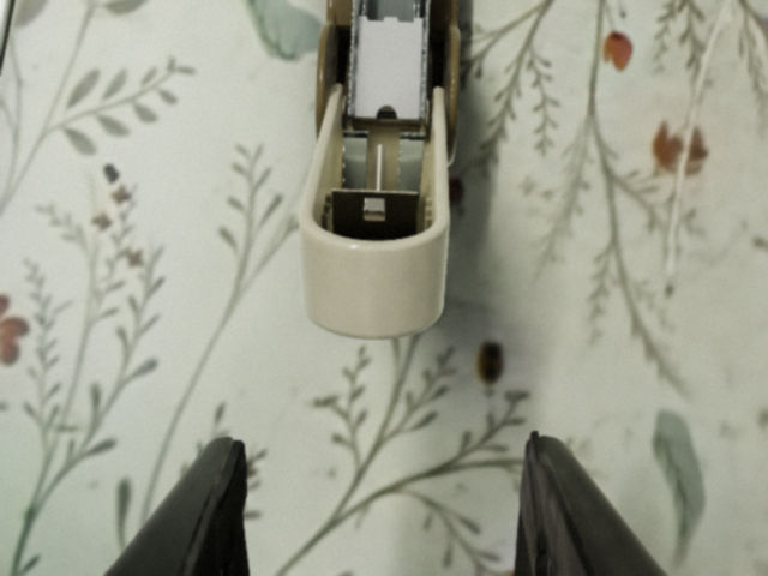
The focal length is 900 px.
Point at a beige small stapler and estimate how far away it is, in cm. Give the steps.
Location: (389, 197)
Opposite edges: (312, 162), (447, 172)
Span in the image = sqrt((447 - 312)^2 + (172 - 162)^2) = 135 px
True span: about 2.1 cm
Depth = focal length * true span / span in the image = 900 * 2.1 / 135 = 14.0 cm
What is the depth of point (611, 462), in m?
0.190
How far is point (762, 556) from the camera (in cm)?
18.9
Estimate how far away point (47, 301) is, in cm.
19.2
